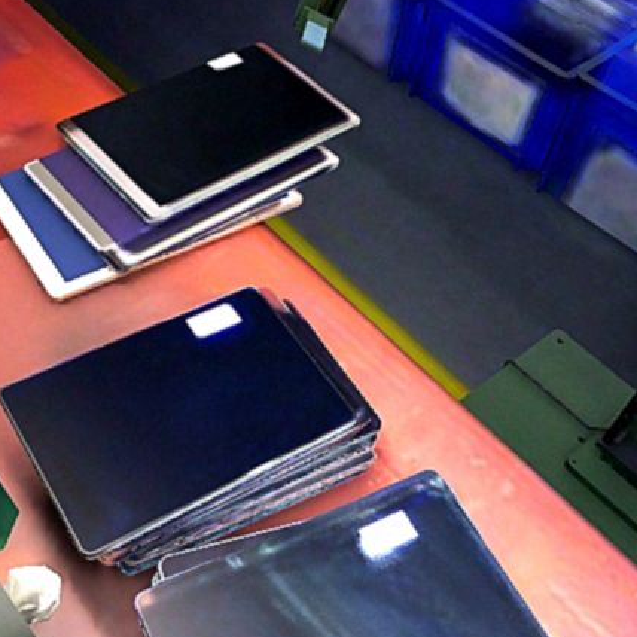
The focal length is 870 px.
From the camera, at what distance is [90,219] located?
0.867 meters

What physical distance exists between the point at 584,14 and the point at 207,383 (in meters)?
1.720

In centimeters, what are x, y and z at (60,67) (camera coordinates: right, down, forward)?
(-31.5, -30.6, 105.7)

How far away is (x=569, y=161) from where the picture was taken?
1.994 m

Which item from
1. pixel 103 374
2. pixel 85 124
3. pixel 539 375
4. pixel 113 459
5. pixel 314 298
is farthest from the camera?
pixel 539 375

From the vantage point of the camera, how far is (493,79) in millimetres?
2052

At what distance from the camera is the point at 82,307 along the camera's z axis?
0.826m

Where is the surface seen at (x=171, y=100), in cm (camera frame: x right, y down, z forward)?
(-16.6, -24.6, 98.4)

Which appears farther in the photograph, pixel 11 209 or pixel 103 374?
pixel 11 209

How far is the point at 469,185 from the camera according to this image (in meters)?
2.069

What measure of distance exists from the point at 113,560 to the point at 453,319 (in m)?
1.277

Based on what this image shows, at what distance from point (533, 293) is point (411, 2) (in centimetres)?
78.5

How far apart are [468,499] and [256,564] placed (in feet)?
0.806

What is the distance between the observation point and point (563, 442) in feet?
4.323

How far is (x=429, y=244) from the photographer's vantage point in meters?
1.924

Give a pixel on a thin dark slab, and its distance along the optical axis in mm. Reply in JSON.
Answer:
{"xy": [189, 545], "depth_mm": 674}

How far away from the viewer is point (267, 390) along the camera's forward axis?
666 millimetres

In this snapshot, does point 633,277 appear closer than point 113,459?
No
